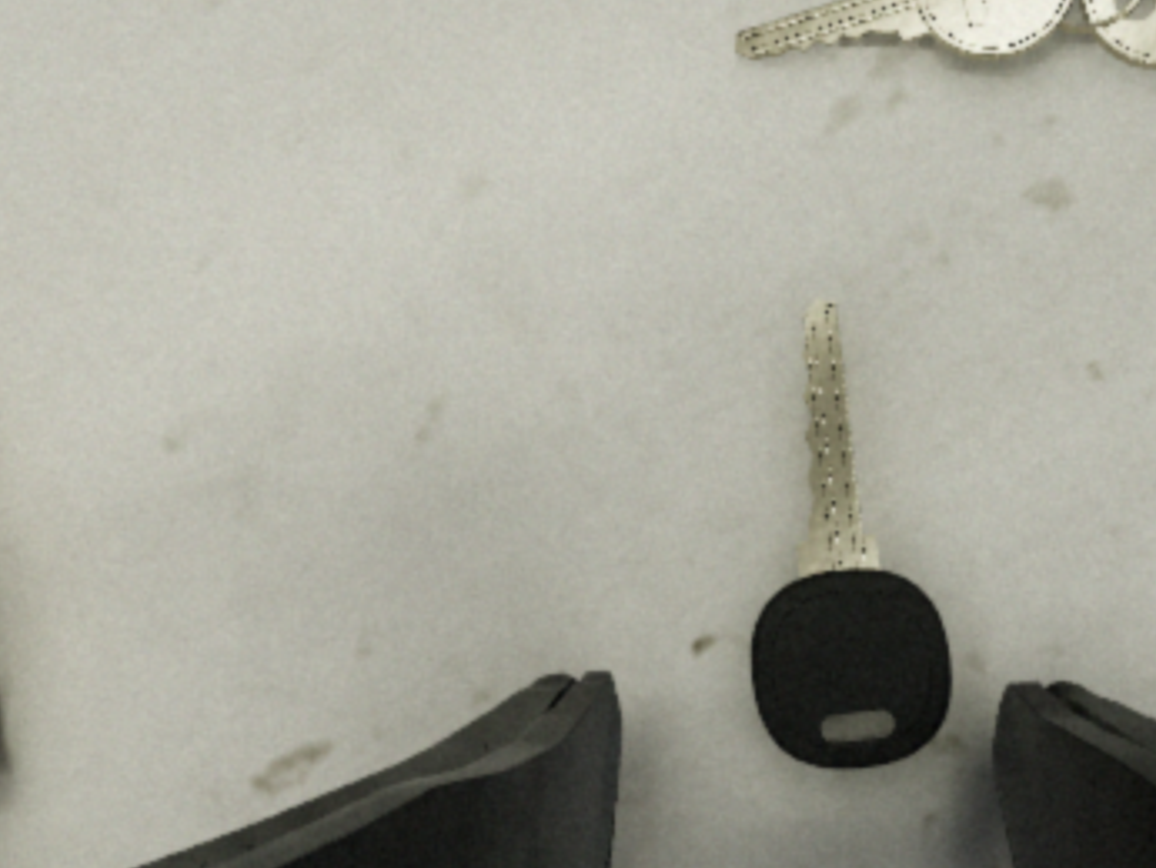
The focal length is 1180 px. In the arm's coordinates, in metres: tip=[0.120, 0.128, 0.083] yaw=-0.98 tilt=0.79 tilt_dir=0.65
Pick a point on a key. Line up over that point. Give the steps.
Key: at (810, 666)
Going straight down, the gripper lands at: (809, 637)
Offset right in the picture ≈ 0.000 m
Offset up in the picture ≈ -0.004 m
Picture right, in the arm's axes = (cos(yaw), sin(yaw)) = (cos(-0.98), sin(-0.98)) = (0.557, -0.830)
Picture up, in the arm's axes = (-sin(yaw), cos(yaw)) = (0.830, 0.557)
Move = offset right * picture right + offset up * picture up = 0.000 * (0.557, -0.830) + (-0.004) * (0.830, 0.557) = (-0.003, -0.002) m
Target = tip + move = (0.120, 0.128) + (-0.003, -0.002) = (0.117, 0.126) m
Length of the move = sqrt((-0.003)^2 + (-0.002)^2) = 0.004 m
Lined up already (within 0.02 m)? 0.004 < 0.02, so yes
